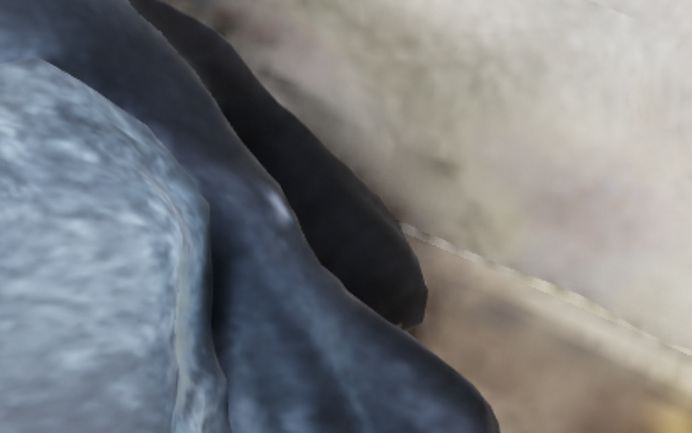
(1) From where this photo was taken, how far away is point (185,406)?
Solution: I'd estimate 27.9 centimetres.
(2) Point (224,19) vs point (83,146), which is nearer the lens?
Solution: It looks like point (83,146) is nearer.
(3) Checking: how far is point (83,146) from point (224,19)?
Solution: Estimated: 8.8 centimetres.
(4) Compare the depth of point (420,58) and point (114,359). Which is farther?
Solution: Point (420,58) sits farther back.
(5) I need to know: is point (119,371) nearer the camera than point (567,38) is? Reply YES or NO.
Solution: YES
